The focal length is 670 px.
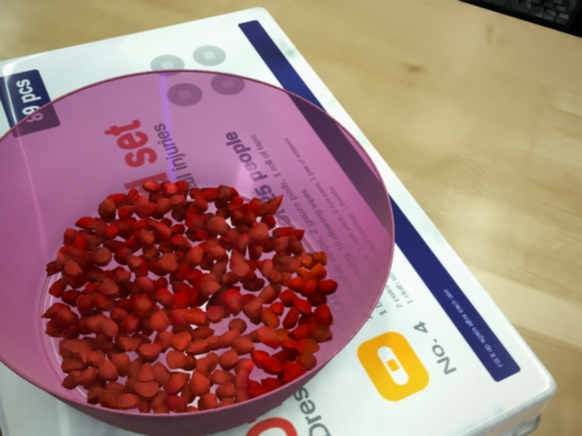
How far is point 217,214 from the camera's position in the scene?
0.238 metres

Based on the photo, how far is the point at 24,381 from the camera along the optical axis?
0.674 feet

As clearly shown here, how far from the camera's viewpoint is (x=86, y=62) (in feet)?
0.962

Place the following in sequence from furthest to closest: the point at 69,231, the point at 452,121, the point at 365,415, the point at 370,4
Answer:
the point at 370,4, the point at 452,121, the point at 69,231, the point at 365,415

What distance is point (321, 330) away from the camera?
20.7 centimetres

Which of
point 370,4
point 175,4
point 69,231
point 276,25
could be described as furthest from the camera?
point 370,4

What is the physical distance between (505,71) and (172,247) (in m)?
0.327

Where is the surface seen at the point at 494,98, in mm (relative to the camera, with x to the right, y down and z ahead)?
(135, -80, 446)

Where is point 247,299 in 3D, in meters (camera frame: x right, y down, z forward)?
(-0.014, 0.026, 0.214)

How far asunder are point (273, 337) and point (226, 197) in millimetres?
57

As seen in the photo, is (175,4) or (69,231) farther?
(175,4)

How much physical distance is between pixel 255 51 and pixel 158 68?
0.045 metres

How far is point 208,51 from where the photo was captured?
30.6 centimetres

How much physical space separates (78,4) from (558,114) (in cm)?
32.8

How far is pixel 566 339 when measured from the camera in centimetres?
32.5

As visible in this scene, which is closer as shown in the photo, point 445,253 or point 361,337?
point 361,337

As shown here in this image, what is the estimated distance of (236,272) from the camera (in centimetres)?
21.5

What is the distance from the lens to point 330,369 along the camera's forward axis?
210 mm

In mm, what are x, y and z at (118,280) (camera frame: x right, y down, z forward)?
(-54, 20, 210)

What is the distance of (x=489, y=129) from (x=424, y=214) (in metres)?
0.193

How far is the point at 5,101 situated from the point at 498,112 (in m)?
0.299

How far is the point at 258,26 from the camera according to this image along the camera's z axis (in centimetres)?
32.1

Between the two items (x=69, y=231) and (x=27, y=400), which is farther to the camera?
(x=69, y=231)
